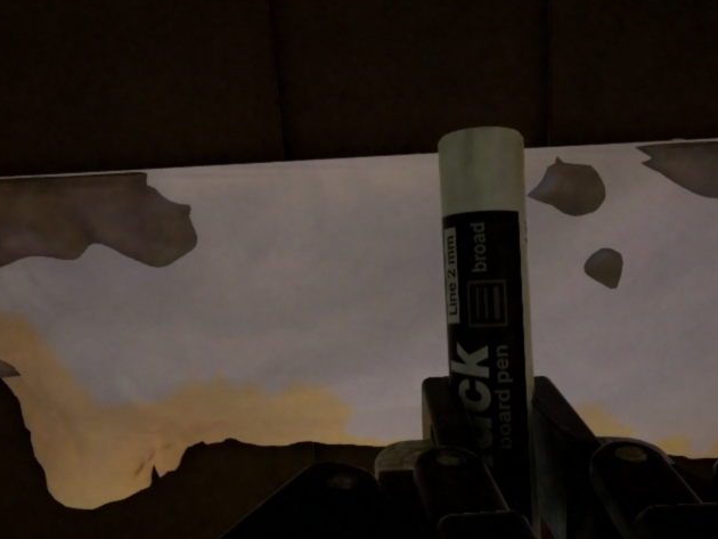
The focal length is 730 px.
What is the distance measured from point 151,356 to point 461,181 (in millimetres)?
160

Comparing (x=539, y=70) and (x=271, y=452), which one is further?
(x=271, y=452)

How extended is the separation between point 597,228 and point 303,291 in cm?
10.6

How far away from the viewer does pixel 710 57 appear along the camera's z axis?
0.846 ft

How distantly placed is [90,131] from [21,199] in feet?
0.113

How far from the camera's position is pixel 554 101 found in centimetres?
26.2

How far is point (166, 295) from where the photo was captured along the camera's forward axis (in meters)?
0.264

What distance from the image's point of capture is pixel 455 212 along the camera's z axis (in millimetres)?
152

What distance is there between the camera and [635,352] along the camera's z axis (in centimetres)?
26.0

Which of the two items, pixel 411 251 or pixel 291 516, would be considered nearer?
pixel 291 516

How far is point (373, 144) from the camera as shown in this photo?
0.888ft

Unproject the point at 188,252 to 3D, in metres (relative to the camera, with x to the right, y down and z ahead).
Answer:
(-0.061, -0.006, 0.261)

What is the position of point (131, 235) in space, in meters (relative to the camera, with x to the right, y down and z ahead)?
(-0.080, -0.012, 0.256)

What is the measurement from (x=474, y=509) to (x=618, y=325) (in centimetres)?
17.3

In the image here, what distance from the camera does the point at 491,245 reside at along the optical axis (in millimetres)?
148

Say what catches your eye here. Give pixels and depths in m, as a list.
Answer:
- black marker [473,299]: 0.148 m

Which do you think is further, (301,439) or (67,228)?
(301,439)

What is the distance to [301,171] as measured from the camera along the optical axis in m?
0.256
